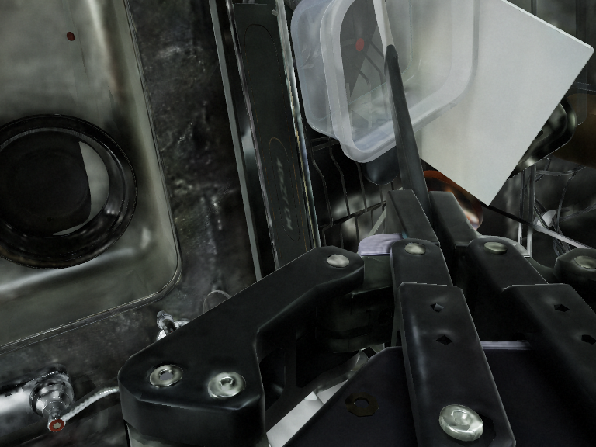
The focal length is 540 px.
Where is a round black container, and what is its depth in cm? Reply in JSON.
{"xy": [51, 162], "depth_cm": 64.6}
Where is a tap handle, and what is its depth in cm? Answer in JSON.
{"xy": [61, 417], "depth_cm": 53.7}
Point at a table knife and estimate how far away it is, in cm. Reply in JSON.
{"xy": [414, 178], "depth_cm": 16.5}
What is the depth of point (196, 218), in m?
0.604
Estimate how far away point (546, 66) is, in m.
0.459
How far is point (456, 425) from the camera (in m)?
0.068
